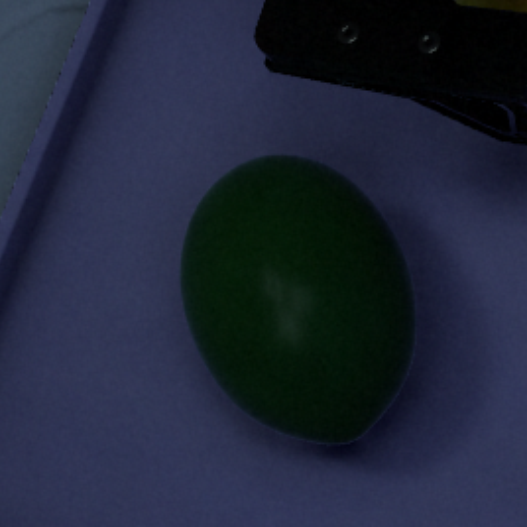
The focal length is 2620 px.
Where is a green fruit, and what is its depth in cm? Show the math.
Pixel: (276, 319)
Edges: (200, 199), (397, 396)
Apparent span = sqrt((397 - 200)^2 + (396 - 199)^2) = 279 px
Actual span ≈ 6.8 cm
Depth = focal length * actual span / apparent span = 2620 * 6.8 / 279 = 63.9 cm
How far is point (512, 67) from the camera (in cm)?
57.4
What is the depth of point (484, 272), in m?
0.684
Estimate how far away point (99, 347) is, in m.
0.683
